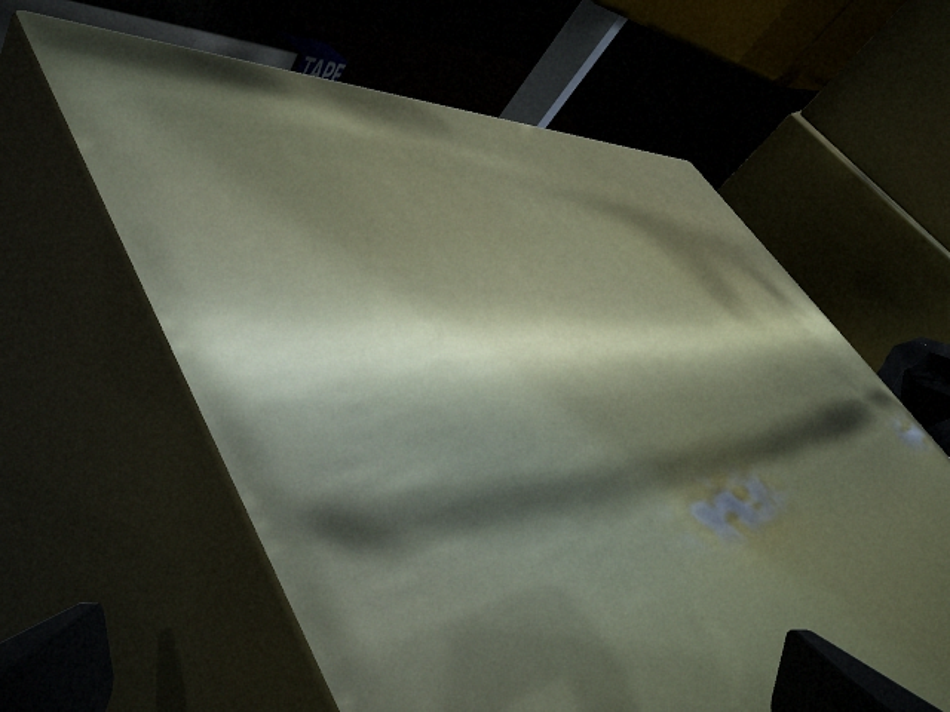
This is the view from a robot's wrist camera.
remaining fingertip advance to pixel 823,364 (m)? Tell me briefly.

Estimated 0.163 m.

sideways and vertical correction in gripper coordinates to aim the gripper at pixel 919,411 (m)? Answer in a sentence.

The alignment correction needed for pixel 919,411 in the tool frame is 0.198 m to the right and 0.085 m down.

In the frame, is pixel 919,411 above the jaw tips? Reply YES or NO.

YES.

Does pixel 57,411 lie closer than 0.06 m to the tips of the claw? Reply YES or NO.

NO

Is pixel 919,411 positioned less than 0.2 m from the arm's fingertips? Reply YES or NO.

NO

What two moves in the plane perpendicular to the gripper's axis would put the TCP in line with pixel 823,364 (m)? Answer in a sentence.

The gripper should go 0.116 m to the right and 0.027 m down.

